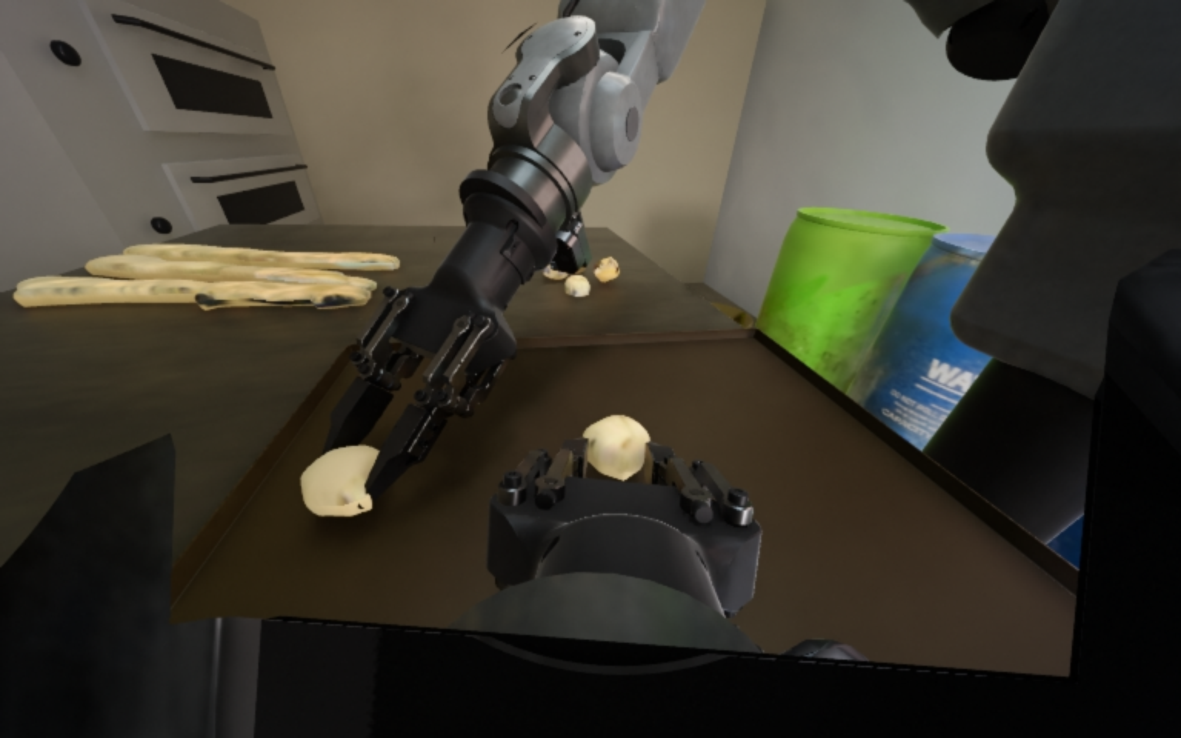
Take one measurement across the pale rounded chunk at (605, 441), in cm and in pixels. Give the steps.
Actual size ≈ 3.9 cm
Endpoints: (583, 434), (643, 454)
Size in pixels = √((643 - 583)² + (454 - 434)²) = 63 px
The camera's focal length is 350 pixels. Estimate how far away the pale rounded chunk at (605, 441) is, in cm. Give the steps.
Depth = focal length · actual size / size in pixels = 350 · 3.9 / 63 = 21.7 cm
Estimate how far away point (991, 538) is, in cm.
21.7
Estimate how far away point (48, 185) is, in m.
0.96
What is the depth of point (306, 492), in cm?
18.1
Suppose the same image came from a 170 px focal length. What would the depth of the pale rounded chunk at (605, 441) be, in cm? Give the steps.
Depth = focal length · actual size / size in pixels = 170 · 3.9 / 63 = 10.5 cm
